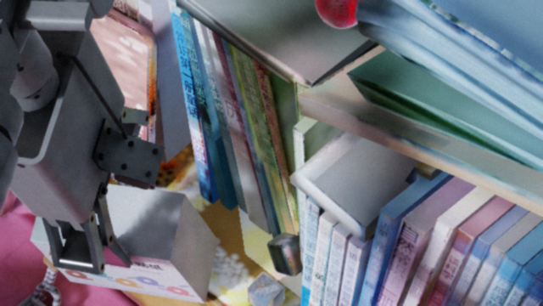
### Can you tell if pixel (460, 158) is closer to the camera than the small grey block near (262, 286)? Yes or no?
yes

### Estimate how far from the lens the green book near (396, 82) is. (Unit: inches) No need to be exact. Number only.
34

### Camera-to-pixel (245, 302) range (inches)? No need to be exact. Number only.
42

### depth of pixel (142, 282)
(Unit: inches) No need to be exact. Number only.
41

### How long would a straight line from the green book near (396, 82) to the small grey block near (262, 286) be (inches)? No need to be exact. Number only.
9

